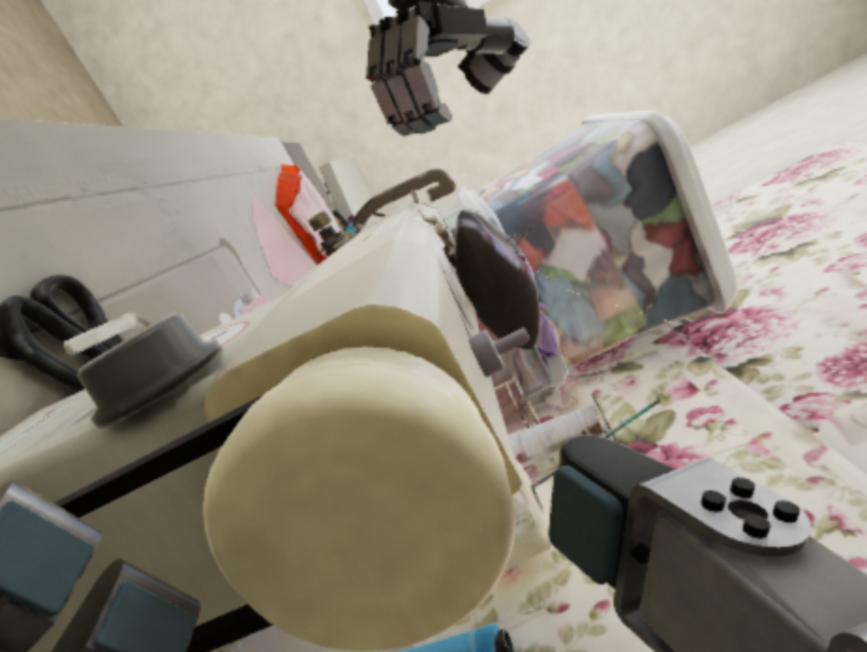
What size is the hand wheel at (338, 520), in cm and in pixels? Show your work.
Actual size ~ 7.5 cm
Edge pixels: (235, 589), (484, 424)
Size in pixels = sqrt((484 - 235)**2 + (589 - 424)**2) = 299 px
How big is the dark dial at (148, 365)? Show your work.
Actual size ~ 4.0 cm
Edge pixels: (92, 399), (198, 335)
Size in pixels = sqrt((198 - 92)**2 + (399 - 335)**2) = 124 px
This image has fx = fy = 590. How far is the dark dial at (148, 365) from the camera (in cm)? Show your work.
Distance = focal length * actual size / size in pixels = 590 * 4.0 / 124 = 19.0 cm
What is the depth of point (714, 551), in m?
0.100
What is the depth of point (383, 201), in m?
0.545
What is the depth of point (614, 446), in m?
0.134
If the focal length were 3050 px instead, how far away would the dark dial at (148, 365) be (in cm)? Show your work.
Distance = focal length * actual size / size in pixels = 3050 * 4.0 / 124 = 98.4 cm
